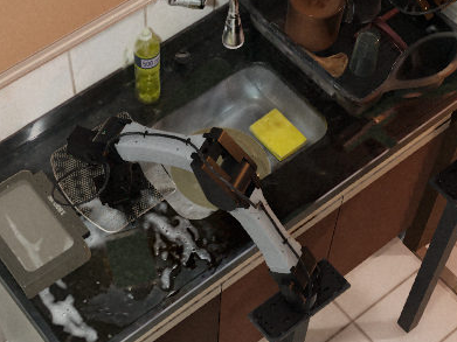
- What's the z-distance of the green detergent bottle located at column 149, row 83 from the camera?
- 2.23 m
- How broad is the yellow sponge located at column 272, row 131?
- 0.12 m
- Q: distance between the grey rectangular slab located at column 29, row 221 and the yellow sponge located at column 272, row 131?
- 0.64 m
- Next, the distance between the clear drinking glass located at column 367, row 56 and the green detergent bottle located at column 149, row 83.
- 0.50 m
